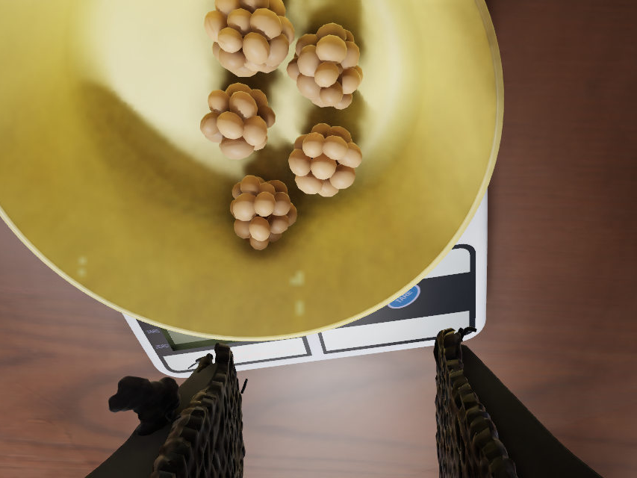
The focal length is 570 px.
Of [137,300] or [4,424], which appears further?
[4,424]

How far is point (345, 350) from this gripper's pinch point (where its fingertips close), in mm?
160

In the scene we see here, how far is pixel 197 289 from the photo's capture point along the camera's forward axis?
165 millimetres

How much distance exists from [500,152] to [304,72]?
10.8 cm

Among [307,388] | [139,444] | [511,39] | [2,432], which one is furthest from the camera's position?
[2,432]

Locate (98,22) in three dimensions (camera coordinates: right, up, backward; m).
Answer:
(-0.059, 0.058, -0.153)

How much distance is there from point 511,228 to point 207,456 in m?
0.195

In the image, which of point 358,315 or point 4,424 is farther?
point 4,424

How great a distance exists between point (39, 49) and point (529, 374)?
0.259 meters

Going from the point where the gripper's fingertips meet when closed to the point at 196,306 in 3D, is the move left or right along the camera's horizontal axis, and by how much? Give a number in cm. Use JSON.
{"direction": "left", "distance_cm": 3.8}

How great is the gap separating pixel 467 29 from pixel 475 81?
0.039 ft

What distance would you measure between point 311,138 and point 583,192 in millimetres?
133

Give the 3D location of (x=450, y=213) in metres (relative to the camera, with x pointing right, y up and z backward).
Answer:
(0.033, 0.006, -0.142)

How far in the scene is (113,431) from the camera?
0.316m

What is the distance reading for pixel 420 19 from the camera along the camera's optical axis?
14.3 centimetres

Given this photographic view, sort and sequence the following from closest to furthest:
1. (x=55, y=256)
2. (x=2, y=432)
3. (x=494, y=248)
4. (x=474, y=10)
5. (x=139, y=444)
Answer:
(x=139, y=444)
(x=474, y=10)
(x=55, y=256)
(x=494, y=248)
(x=2, y=432)

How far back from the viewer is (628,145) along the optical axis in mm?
219

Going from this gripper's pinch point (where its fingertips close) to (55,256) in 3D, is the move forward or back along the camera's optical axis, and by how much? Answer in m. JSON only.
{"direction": "forward", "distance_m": 0.044}

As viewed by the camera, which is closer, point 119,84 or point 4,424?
point 119,84

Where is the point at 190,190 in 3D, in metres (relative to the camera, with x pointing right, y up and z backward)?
(-0.041, 0.015, -0.182)

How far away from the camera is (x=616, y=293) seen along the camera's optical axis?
260mm

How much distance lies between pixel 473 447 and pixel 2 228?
23.3cm

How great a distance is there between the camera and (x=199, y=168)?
0.585 ft

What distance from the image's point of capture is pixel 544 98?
208 mm

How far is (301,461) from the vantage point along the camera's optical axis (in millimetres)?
332

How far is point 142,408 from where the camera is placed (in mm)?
74

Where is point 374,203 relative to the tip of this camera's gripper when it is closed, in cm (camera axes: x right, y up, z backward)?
(1.4, 3.6, -6.9)
